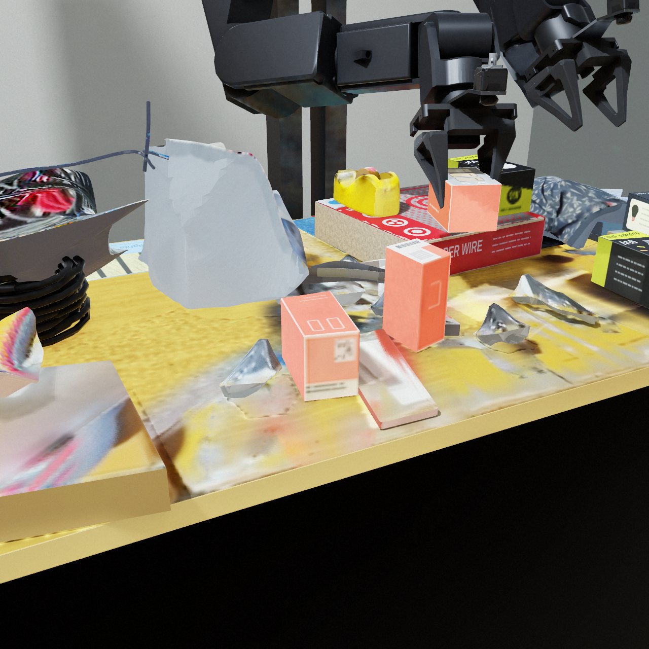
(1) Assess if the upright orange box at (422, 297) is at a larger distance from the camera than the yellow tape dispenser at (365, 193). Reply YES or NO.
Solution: NO
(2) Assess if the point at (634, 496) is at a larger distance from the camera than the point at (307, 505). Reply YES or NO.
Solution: YES
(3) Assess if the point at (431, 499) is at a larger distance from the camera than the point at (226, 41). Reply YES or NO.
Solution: NO
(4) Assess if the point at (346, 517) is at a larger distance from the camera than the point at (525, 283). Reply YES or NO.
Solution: NO
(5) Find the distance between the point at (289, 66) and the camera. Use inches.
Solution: 33.0 inches
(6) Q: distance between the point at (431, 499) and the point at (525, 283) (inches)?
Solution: 11.4 inches
